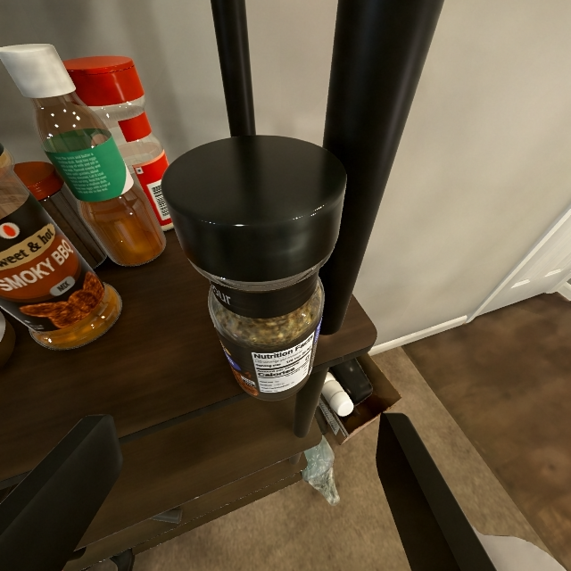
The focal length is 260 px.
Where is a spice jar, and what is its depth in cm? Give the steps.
Location: (96, 189)
Edges: (70, 190), (123, 159)
Size in pixels = √((123 − 70)² + (190 − 159)²) = 61 px
Real size ≈ 4.2 cm
Distance = focal length × real size / size in pixels = 260 × 4.2 / 61 = 17.9 cm
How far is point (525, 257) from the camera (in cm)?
113.7
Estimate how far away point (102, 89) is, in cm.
17.3
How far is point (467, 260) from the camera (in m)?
1.002
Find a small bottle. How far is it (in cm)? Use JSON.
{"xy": [257, 324], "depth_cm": 9.5}
